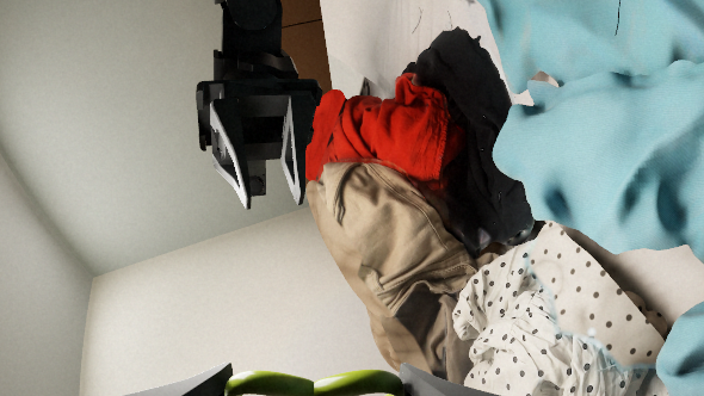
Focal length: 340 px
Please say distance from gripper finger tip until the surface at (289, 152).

Distance is 0.184 meters.

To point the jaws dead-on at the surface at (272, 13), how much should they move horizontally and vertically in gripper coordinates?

Move the gripper 0.042 meters left and 0.234 meters up.

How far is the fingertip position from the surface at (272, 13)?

Estimated at 0.297 meters.

